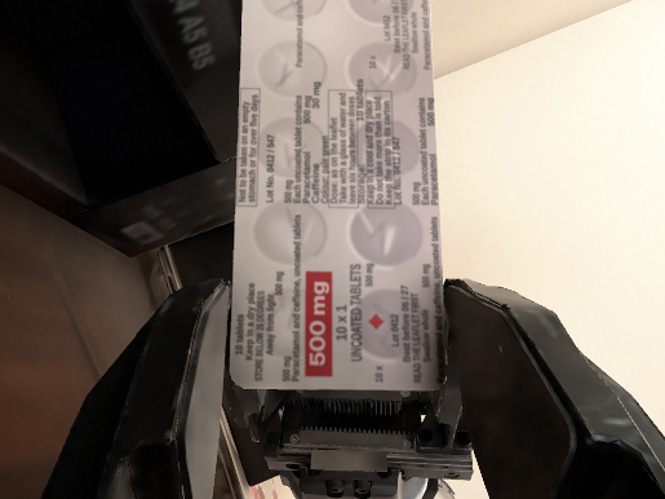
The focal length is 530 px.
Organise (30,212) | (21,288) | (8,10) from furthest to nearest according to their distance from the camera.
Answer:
1. (8,10)
2. (30,212)
3. (21,288)

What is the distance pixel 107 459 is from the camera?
52 millimetres

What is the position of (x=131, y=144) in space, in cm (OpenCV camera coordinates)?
(-11.7, -6.1, 30.3)

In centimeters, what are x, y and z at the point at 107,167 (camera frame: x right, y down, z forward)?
(-13.0, -4.7, 30.0)

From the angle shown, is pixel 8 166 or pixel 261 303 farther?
pixel 8 166

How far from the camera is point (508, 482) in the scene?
0.077 m

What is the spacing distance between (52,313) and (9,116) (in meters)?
0.092

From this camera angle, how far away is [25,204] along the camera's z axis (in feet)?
0.824

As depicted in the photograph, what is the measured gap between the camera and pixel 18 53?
27.9 cm

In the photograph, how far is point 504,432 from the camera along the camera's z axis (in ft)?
0.260

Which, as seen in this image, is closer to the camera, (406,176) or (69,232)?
(406,176)

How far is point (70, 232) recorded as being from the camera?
29.5 centimetres

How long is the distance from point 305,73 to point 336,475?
143mm

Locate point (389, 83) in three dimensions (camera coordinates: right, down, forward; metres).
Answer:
(0.012, -0.037, 0.120)

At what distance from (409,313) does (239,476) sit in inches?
12.02

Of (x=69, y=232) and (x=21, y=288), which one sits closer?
(x=21, y=288)

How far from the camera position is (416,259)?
0.364ft

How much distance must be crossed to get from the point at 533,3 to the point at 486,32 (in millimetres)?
96

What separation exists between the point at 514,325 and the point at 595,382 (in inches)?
0.54

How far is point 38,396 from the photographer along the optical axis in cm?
19.7

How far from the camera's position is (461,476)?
201 mm

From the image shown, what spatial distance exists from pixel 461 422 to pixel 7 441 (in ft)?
0.515

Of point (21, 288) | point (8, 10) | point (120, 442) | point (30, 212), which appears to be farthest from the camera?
point (8, 10)
